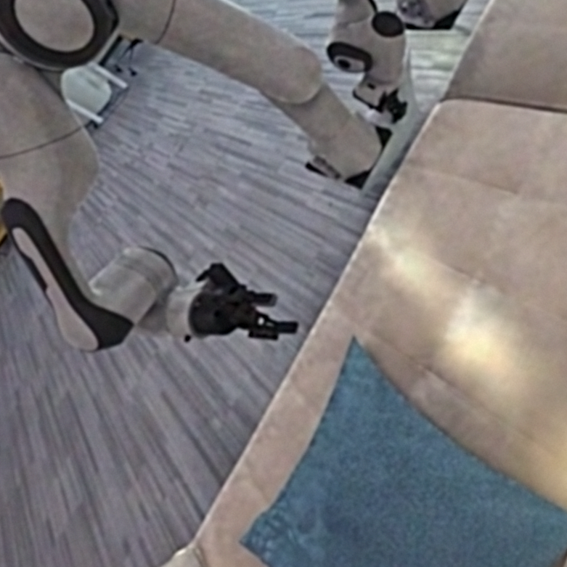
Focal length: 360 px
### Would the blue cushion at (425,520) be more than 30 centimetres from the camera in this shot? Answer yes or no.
Yes.

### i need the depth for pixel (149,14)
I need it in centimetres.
48.3 centimetres.

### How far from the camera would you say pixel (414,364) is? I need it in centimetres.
71.5 centimetres.

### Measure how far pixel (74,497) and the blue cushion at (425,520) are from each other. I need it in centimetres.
190.3 centimetres.

